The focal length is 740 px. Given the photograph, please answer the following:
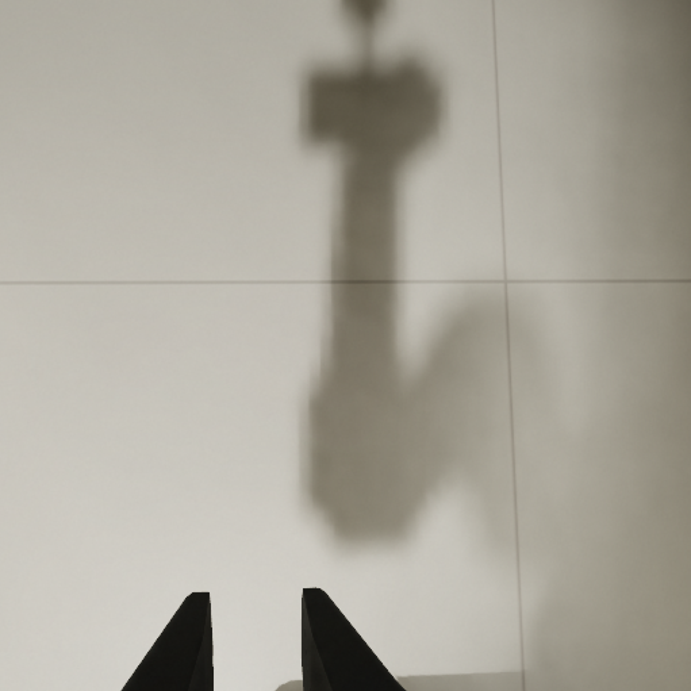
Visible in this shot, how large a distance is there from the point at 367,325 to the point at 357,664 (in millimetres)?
943

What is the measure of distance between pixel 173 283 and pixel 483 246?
0.429 meters

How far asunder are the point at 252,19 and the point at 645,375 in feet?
2.425

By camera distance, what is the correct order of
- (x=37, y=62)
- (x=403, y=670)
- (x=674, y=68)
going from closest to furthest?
(x=403, y=670)
(x=37, y=62)
(x=674, y=68)

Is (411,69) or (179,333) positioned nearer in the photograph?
(179,333)

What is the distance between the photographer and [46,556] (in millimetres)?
917

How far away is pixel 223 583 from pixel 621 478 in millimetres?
554

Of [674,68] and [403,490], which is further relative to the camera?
[674,68]

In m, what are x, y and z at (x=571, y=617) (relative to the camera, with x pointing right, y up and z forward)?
(0.299, -0.362, 0.987)

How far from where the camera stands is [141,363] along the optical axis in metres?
0.975

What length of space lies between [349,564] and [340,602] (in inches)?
1.98

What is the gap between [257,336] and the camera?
1.001 m

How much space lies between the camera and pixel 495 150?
1088mm

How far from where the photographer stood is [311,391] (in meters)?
0.997

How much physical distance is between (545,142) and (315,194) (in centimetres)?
33.6

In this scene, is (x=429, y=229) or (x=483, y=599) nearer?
(x=483, y=599)

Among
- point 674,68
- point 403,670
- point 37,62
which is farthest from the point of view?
point 674,68

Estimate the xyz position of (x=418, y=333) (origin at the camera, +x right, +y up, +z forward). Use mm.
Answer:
(98, 15, 1029)

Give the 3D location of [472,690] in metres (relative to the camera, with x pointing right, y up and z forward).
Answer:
(0.166, -0.451, 0.955)

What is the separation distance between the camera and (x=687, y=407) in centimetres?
105.7

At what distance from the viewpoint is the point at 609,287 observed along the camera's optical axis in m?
1.074

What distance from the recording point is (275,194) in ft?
3.404

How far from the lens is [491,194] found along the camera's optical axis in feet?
3.530
